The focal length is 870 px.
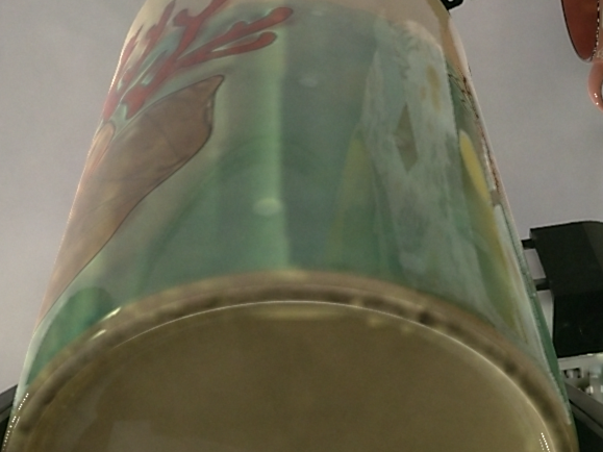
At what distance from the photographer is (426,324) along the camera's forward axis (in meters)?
0.096

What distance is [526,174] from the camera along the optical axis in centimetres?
90.4

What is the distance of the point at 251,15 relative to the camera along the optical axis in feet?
0.526

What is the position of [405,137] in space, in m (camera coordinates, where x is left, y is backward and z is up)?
(-0.015, -0.127, 0.013)

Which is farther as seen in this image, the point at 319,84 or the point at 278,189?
the point at 319,84

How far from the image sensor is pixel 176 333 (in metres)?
0.099

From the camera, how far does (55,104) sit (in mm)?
866

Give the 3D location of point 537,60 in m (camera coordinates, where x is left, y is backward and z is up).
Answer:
(-0.231, -0.844, 0.161)

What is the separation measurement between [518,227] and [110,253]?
2.841ft

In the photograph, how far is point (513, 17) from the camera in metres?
0.822

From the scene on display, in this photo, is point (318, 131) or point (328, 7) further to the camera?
point (328, 7)

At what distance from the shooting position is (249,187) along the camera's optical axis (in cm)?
10.9

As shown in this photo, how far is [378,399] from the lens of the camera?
10.5cm

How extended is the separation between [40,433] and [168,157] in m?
0.040

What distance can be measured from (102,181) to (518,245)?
0.064 m

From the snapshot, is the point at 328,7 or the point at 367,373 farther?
the point at 328,7

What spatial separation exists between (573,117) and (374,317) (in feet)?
2.716

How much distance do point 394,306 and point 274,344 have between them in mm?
15

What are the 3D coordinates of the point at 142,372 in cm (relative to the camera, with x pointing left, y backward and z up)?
(1.9, -10.2, -1.7)

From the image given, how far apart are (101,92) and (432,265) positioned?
799 millimetres

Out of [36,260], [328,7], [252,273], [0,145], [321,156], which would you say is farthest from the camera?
[36,260]

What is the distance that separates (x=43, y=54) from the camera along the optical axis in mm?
841

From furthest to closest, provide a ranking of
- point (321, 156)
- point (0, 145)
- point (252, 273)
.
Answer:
point (0, 145) → point (321, 156) → point (252, 273)
